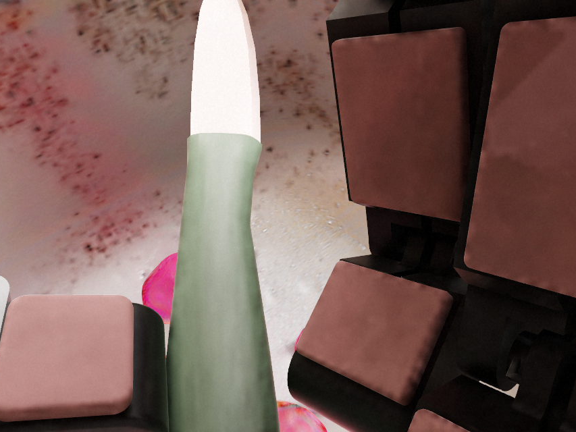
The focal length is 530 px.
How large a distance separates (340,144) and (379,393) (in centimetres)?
23.9

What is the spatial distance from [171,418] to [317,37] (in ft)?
0.722

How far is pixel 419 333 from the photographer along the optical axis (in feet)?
0.271

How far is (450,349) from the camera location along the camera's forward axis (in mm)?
84

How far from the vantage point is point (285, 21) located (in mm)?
265

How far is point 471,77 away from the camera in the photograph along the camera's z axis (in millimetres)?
76

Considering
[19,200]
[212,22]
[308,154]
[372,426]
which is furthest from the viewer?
[308,154]

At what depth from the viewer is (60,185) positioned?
0.268 metres

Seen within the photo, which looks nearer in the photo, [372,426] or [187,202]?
[372,426]

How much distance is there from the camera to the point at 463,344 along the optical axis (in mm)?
73

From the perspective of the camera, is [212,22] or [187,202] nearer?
[187,202]

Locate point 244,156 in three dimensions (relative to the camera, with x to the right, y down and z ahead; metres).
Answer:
(-0.011, -0.015, 0.133)

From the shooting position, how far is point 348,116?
0.301 ft

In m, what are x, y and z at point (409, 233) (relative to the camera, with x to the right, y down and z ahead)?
(0.024, 0.004, 0.105)

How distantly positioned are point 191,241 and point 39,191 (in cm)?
18.3

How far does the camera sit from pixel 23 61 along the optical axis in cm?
22.5

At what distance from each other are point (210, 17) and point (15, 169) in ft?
0.437
